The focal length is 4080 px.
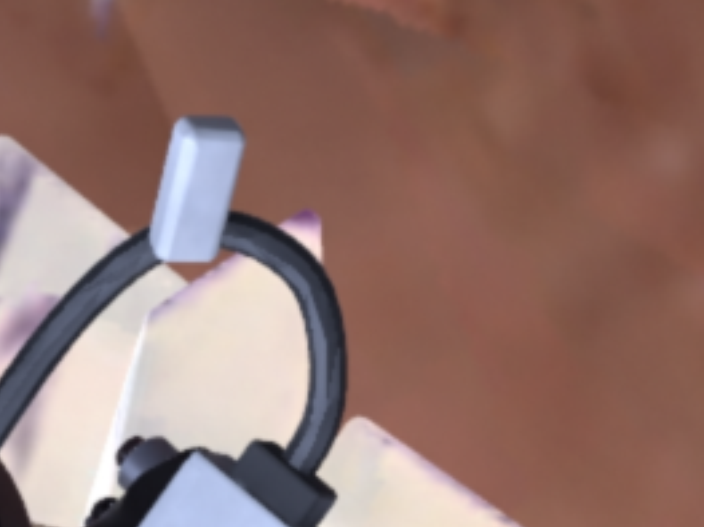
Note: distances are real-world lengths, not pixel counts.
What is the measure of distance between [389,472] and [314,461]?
34.8 cm

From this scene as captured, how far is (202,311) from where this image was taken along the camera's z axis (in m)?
0.797

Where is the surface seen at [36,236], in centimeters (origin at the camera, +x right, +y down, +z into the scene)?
(-6.9, -0.6, 89.9)

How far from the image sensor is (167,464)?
0.611 metres

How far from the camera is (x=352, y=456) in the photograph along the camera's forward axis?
816 millimetres

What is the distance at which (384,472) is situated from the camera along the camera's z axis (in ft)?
2.673

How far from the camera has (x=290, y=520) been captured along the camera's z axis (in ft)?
1.528

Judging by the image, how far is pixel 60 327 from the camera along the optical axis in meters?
0.464

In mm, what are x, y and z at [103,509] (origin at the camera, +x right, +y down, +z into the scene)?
(-38, 37, 619)

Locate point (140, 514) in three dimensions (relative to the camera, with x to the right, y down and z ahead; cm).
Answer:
(-3.1, 3.7, 60.3)

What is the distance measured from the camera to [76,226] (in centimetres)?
90.4

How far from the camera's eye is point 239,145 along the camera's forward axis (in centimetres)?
45.4

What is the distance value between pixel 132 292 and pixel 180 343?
0.106 metres

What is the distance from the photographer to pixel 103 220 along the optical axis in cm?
90.7
